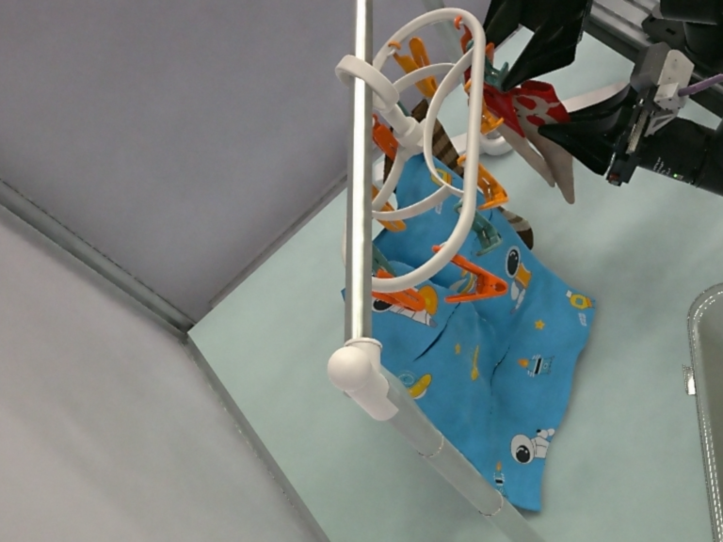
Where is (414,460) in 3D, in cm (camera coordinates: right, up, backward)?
(6.3, -22.6, -112.7)

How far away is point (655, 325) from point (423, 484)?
32.6 cm

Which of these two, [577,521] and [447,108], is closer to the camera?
[577,521]

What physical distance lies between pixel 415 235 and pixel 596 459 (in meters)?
0.341

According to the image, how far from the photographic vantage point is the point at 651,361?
105.7 centimetres

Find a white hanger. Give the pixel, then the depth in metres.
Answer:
(472, 43), 0.851 metres

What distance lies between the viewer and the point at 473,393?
993 mm

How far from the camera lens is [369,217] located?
0.691 meters

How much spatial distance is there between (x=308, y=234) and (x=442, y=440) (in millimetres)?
703

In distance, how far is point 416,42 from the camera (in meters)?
0.958

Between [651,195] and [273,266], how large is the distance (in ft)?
1.753

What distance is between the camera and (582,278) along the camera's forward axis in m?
1.143

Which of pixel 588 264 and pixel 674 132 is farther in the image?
pixel 588 264

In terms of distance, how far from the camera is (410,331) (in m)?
0.903

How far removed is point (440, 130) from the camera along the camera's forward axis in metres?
0.997

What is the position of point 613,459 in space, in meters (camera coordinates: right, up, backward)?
(0.274, -0.206, -1.024)

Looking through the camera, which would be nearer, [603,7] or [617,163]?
[617,163]

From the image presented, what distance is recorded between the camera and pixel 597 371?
1.080m
